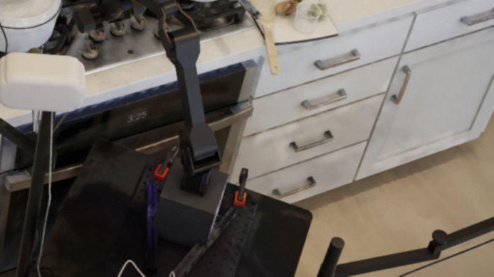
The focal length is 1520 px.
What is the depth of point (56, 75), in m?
3.049
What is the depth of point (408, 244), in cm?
497.1
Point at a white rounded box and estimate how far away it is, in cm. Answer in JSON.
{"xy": [24, 70], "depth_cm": 304.2}
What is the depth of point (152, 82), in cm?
396.3
